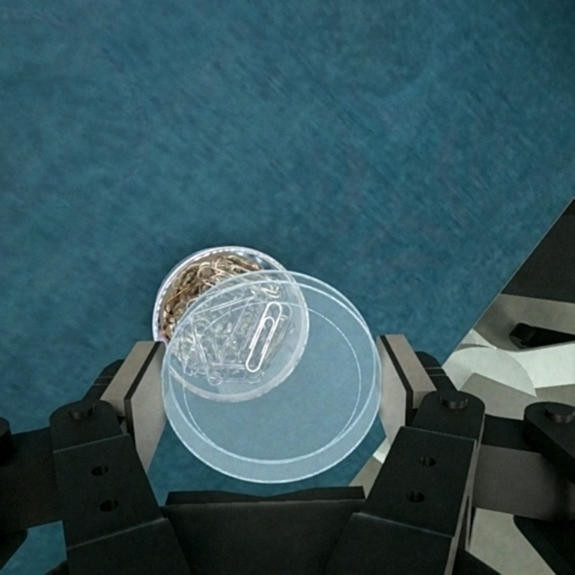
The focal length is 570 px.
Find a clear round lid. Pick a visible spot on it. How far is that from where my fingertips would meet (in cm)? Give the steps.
Where the fingertips would meet: pixel (272, 374), depth ≈ 15.6 cm
Clear round lid: pixel (287, 378), depth ≈ 15.1 cm
Ahead = object depth - fingertip depth = 15.1 - 15.6 = -0.5 cm
Right of the fingertips ≈ 0.4 cm
Down from the fingertips ≈ 0.0 cm
Distance = sqrt(ahead^2 + right^2 + down^2) = sqrt((-0.5)^2 + 0.4^2 + 0.0^2) = 0.6 cm
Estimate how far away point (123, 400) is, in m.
0.120
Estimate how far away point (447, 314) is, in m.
0.268
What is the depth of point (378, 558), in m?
0.063
